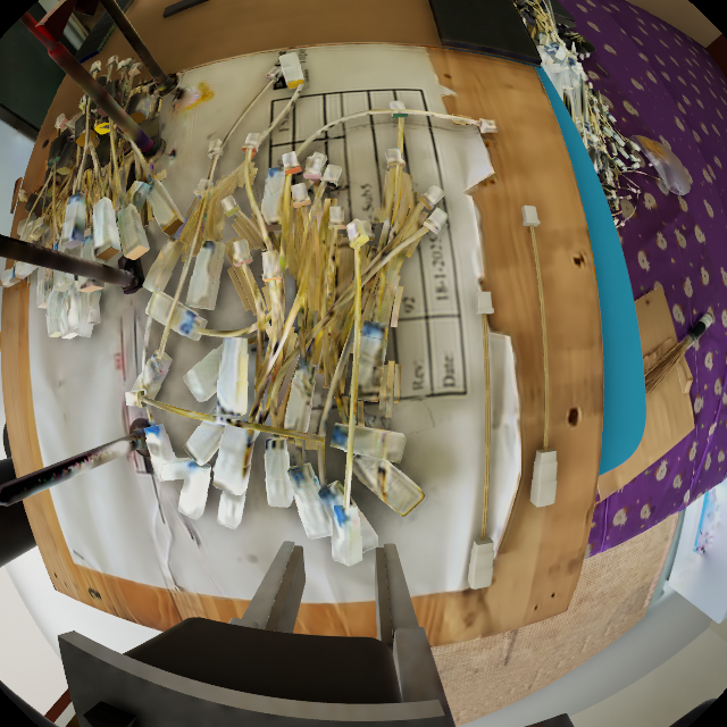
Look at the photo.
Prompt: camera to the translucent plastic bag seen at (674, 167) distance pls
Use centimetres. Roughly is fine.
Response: Roughly 42 cm from the viewpoint.

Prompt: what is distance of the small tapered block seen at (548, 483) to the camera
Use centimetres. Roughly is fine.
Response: Its depth is about 14 cm.

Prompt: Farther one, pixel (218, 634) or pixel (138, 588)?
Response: That would be pixel (138, 588).

